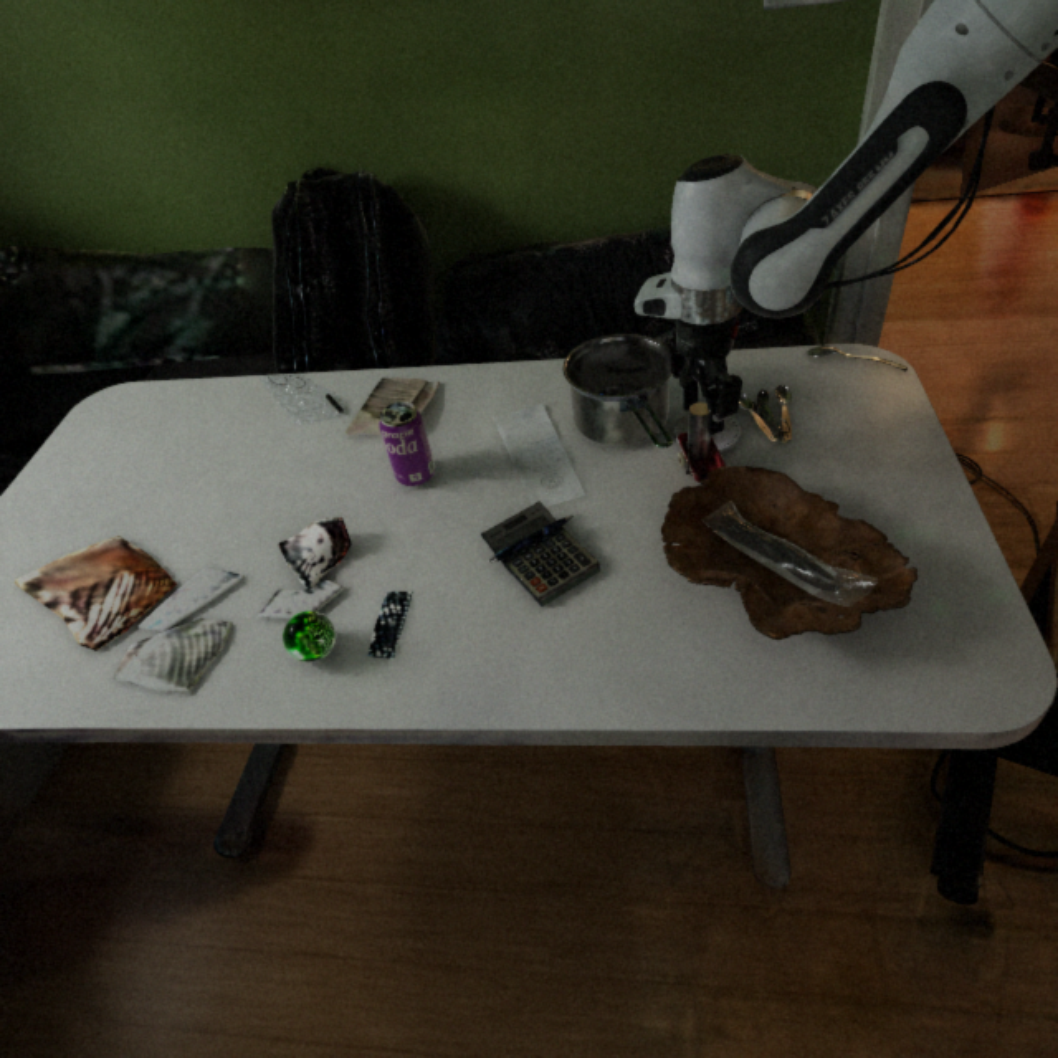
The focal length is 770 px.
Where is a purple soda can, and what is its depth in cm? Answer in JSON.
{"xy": [400, 437], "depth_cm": 112.7}
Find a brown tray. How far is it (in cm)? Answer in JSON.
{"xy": [807, 528], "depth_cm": 101.6}
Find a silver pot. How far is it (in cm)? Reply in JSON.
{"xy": [630, 372], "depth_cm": 128.7}
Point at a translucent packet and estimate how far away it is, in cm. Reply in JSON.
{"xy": [799, 571], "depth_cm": 94.7}
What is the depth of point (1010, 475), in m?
2.08
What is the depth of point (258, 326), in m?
1.88
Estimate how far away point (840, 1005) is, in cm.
127.8
